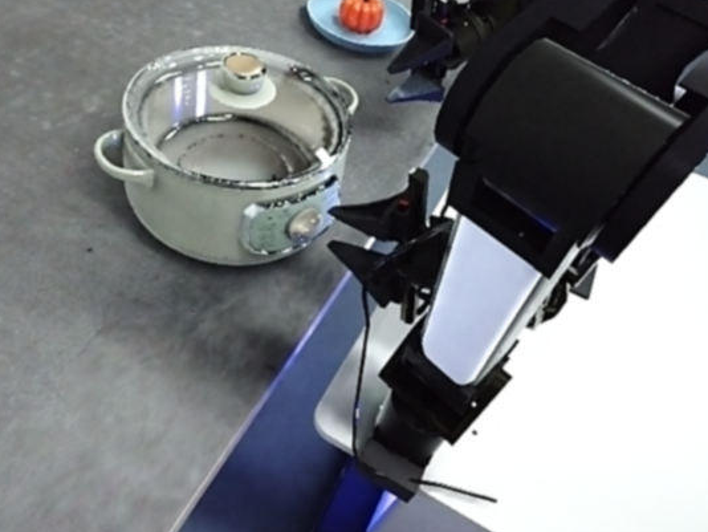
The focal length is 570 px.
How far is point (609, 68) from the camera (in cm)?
23.8
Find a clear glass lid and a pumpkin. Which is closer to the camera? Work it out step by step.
Clear glass lid: at (198, 102), depth ≈ 55.6 cm
Pumpkin: at (366, 19), depth ≈ 97.3 cm
Comparison: 55.6 < 97.3
Answer: clear glass lid
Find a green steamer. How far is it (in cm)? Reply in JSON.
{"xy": [273, 222], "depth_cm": 55.4}
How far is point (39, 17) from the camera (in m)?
0.884
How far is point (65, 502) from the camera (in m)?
0.453
